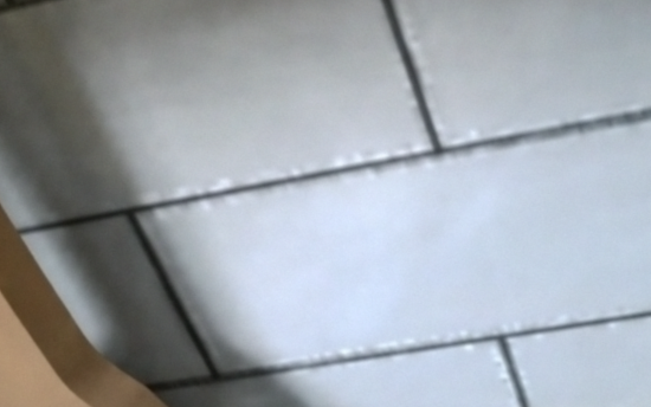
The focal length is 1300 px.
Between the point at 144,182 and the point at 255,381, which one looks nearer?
the point at 144,182

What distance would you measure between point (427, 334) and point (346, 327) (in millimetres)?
13

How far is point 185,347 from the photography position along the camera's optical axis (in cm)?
21.5

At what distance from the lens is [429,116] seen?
180 mm

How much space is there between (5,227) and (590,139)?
0.08 m

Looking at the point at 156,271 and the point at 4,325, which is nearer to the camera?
the point at 4,325

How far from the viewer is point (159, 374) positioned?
220mm

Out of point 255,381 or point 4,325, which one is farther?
point 255,381

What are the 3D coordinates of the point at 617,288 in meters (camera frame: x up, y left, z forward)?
(-0.013, -0.044, 0.195)

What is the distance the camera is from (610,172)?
0.596 feet

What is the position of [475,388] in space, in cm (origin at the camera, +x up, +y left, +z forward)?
(-3.1, -2.5, 21.3)

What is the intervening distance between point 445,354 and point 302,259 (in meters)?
0.03

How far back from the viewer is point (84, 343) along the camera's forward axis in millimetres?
190

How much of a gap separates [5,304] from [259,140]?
0.137 feet

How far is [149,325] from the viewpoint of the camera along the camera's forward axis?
21.3 cm

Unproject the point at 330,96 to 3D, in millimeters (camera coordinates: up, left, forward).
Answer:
(15, -1, 179)

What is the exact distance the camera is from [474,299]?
20.0 cm

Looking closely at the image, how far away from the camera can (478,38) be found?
17.1 centimetres

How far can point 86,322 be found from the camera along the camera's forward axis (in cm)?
21.4

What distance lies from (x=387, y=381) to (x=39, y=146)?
0.224ft

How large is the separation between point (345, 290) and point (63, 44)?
5.7cm
